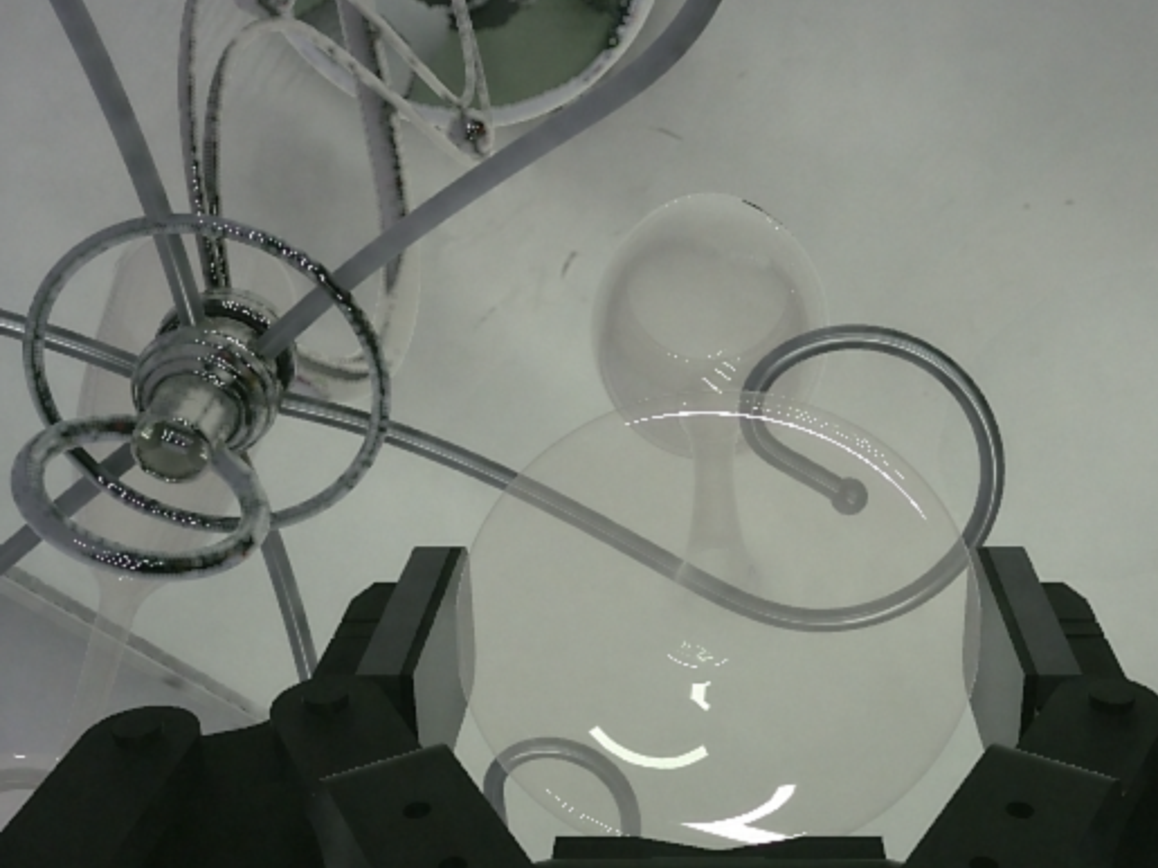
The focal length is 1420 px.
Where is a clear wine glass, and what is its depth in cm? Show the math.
Pixel: (819, 671)
Endpoints: (537, 455), (977, 665)
Size in the image = √((977 − 537)² + (665 − 455)²) = 488 px
Actual size ≈ 6.4 cm
Depth = focal length × actual size / size in the image = 1420 × 6.4 / 488 = 18.6 cm
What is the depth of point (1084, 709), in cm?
15.2
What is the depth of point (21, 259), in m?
0.570
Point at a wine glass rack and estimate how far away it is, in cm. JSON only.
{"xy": [444, 32], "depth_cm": 50.1}
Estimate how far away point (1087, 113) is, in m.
0.548
